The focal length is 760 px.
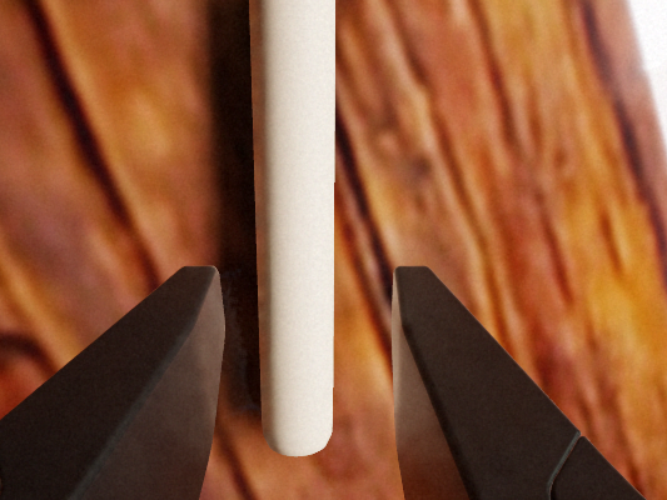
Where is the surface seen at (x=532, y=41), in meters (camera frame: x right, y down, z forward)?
(0.041, -0.043, 0.155)

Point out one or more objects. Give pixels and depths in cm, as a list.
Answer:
- wooden drumstick [284, 238]: 13.5 cm

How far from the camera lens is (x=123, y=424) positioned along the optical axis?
0.06 meters

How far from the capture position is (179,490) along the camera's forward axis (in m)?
0.08

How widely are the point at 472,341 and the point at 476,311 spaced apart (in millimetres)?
98

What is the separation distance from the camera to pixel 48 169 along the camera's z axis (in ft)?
0.45

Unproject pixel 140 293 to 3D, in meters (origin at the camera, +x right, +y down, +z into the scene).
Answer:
(-0.037, 0.008, 0.147)

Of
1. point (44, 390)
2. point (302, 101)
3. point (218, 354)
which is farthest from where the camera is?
point (302, 101)

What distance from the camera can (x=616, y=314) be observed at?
178mm

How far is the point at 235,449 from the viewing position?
16.1 centimetres

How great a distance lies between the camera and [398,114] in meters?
0.15

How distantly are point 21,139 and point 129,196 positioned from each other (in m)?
0.02

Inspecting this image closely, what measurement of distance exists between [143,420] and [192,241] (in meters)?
0.09

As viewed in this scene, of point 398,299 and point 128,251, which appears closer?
point 398,299

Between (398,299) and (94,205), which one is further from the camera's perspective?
(94,205)

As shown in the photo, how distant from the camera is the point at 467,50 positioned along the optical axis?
0.15 m

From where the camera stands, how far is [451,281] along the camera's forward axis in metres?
0.16
